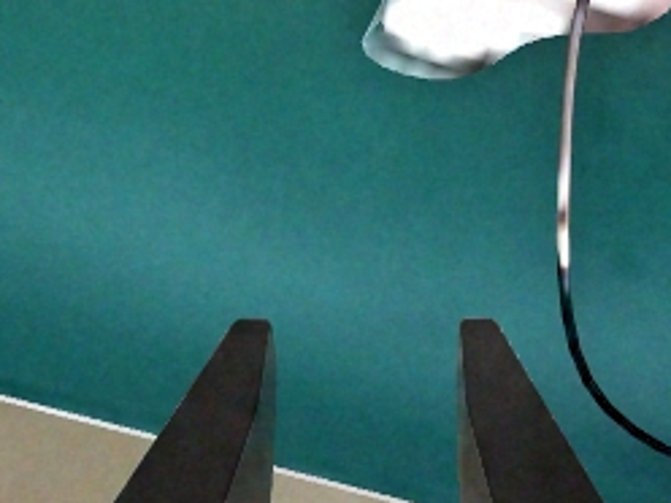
(1) Not the pixel distance, the real one: how far is the surface at <626, 12> from the surface at <564, 277> in mm? Reply in plain English.
Solution: 50 mm
(2) Not the pixel distance, the real one: how far is the surface at <599, 404> from the surface at <528, 36> in mm? Reply in plain English.
Solution: 74 mm
(3) Not the pixel distance, the real one: how far is the surface at <499, 9> from the surface at <261, 477> in mm? Reply in plain English.
Solution: 106 mm
(4) Compare the depth of the surface at <528, 36> and the surface at <261, 477>. Which is farther? Reply in plain English.
Solution: That would be the surface at <528, 36>.
(5) Of the surface at <244, 442> and the surface at <564, 277>, which has the smaller depth? Reply in plain English.
Solution: I'd say the surface at <244, 442>.
